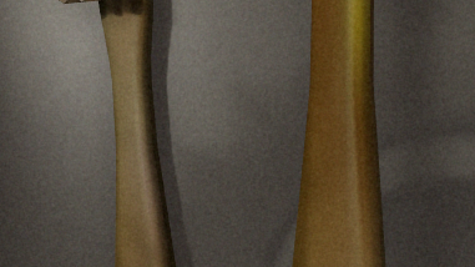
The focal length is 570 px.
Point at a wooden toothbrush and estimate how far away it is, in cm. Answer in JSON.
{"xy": [327, 233], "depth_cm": 7.4}
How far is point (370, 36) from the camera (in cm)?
7.0
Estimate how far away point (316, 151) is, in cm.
7.3
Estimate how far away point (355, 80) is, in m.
0.069
